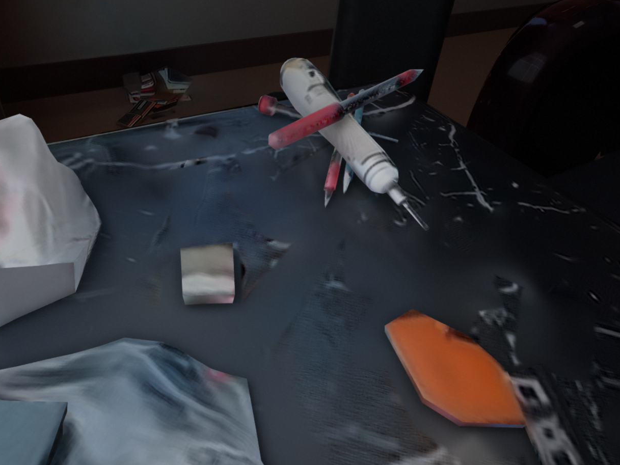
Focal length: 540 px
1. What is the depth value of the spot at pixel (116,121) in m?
1.579 meters
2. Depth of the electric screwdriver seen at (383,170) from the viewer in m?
0.373 meters
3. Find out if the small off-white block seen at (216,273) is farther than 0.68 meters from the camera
No
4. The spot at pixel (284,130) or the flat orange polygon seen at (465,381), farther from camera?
The spot at pixel (284,130)
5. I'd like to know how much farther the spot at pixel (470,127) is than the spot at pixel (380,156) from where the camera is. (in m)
0.388 meters
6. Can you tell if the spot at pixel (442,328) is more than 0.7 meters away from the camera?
No
